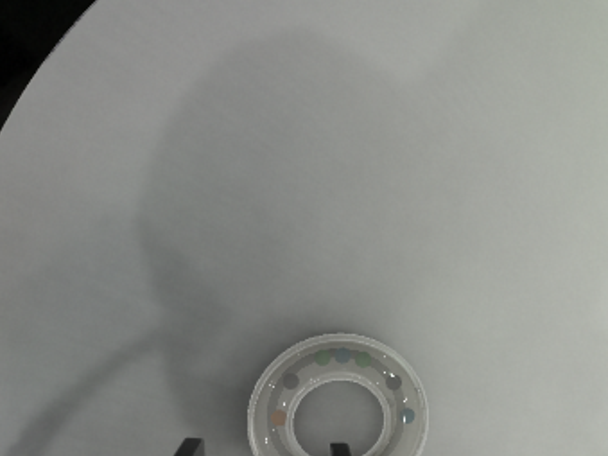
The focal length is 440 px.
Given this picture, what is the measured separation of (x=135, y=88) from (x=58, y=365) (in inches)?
6.03

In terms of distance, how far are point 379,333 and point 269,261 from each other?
62 millimetres

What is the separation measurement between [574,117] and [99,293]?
0.919 ft

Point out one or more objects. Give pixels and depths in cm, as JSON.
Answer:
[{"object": "clear ring", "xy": [271, 424], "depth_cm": 17.8}]

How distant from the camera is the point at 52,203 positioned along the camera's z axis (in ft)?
0.699

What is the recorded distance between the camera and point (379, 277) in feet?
0.686

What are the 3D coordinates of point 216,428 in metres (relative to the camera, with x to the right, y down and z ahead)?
(-0.043, 0.097, 0.198)

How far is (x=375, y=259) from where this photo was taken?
0.210m

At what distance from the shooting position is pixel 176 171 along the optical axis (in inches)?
8.48

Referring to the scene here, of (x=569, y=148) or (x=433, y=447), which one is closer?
(x=433, y=447)

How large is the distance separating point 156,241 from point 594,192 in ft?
0.786

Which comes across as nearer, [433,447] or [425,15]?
[433,447]

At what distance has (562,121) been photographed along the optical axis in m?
0.222

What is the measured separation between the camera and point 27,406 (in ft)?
0.647

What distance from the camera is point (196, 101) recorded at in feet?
0.725

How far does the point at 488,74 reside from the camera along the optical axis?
22.5cm

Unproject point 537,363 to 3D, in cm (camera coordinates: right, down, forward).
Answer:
(12.3, 6.9, 20.3)

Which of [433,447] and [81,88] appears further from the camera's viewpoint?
[81,88]
